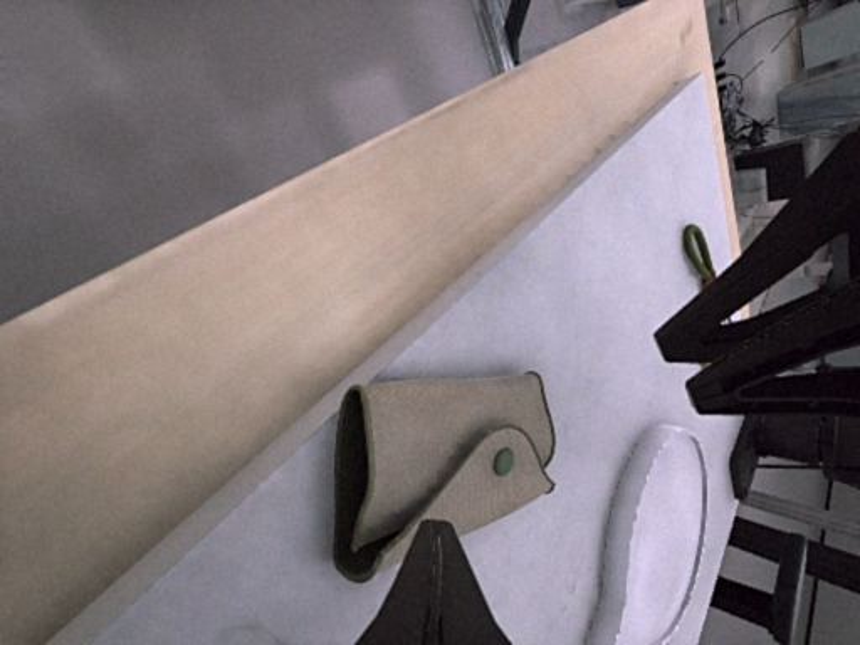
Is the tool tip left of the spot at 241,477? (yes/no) No
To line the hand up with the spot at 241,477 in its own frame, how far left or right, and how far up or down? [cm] 6.7 cm to the left and 1.6 cm down
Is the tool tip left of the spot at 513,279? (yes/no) Yes
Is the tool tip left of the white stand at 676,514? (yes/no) Yes
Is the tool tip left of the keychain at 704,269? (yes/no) Yes
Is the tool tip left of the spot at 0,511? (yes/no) No
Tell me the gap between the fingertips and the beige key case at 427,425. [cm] 5.3 cm
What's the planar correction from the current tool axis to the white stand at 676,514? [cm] 20.6 cm to the right and 17.6 cm down
